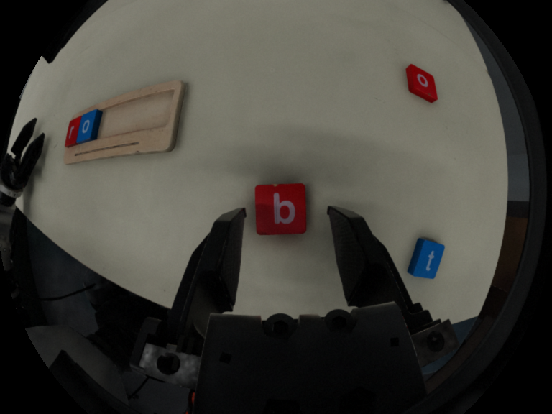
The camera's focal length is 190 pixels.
the wooden tray at x=132, y=129 to point x=419, y=125 dist ... 9.9 inches
3D dist point x=262, y=153 to point x=463, y=216 ... 8.1 inches
point x=290, y=307 depth ... 5.3 inches
3D dist point x=290, y=307 to point x=453, y=141 ... 8.7 inches
distance from point x=122, y=96 to point x=360, y=171 ... 8.7 inches
